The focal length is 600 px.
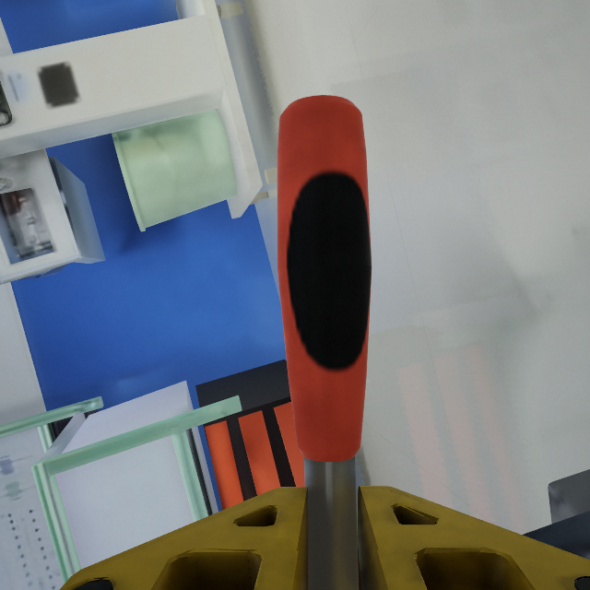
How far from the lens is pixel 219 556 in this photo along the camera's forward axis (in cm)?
7.3

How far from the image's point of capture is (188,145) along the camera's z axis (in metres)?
1.716

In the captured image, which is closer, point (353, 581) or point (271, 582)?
point (271, 582)

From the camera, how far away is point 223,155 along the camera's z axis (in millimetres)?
1746

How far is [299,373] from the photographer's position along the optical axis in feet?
0.298

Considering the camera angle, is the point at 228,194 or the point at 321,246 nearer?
the point at 321,246

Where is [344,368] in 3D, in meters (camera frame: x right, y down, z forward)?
(0.007, 0.011, 0.089)

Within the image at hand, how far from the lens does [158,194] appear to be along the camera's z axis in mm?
1724

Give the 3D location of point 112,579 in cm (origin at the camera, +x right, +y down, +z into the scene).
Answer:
(-2.0, 3.1, 6.7)

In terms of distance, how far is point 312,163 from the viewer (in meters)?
0.089

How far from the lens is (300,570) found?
78 millimetres

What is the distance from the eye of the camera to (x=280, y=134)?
94mm

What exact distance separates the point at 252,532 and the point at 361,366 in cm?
2.9

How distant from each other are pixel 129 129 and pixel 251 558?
176.7 cm

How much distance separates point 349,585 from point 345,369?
33 millimetres

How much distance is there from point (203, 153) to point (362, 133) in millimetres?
1699

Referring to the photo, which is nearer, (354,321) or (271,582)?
(271,582)
